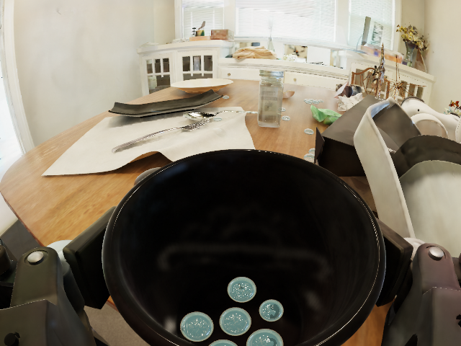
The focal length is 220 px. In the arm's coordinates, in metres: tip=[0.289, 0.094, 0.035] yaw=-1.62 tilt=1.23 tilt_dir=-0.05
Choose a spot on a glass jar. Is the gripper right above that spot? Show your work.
Glass jar: at (274, 104)
Going straight down, the gripper lands at: (235, 283)
Gap right in the picture ≈ 0.077 m
Gap up in the picture ≈ 0.306 m
Picture right, in the arm's axes = (cos(yaw), sin(yaw)) = (cos(-1.62), sin(-1.62)) = (-0.049, -0.999)
Picture up, in the arm's axes = (-sin(yaw), cos(yaw)) = (0.999, -0.049)
Move = gap right × picture right + gap up × picture up = 0.077 × (-0.049, -0.999) + 0.306 × (0.999, -0.049) = (0.302, -0.092) m
Goal = tip + move = (0.289, 0.094) + (0.302, -0.092) = (0.591, 0.002) m
Length of the move = √(0.302² + (-0.092)²) = 0.316 m
Lined up (within 0.02 m)? 0.316 ≥ 0.02, so no
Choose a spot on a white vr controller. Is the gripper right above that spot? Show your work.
White vr controller: at (425, 116)
Going straight down, the gripper lands at: (235, 283)
Gap right in the picture ≈ 0.302 m
Gap up in the picture ≈ 0.174 m
Picture right, in the arm's axes = (cos(yaw), sin(yaw)) = (cos(-1.62), sin(-1.62)) = (-0.049, -0.999)
Picture up, in the arm's axes = (-sin(yaw), cos(yaw)) = (0.999, -0.049)
Move = gap right × picture right + gap up × picture up = 0.302 × (-0.049, -0.999) + 0.174 × (0.999, -0.049) = (0.159, -0.310) m
Goal = tip + move = (0.289, 0.094) + (0.159, -0.310) = (0.448, -0.216) m
Length of the move = √(0.159² + (-0.310)²) = 0.348 m
Lined up (within 0.02 m)? 0.348 ≥ 0.02, so no
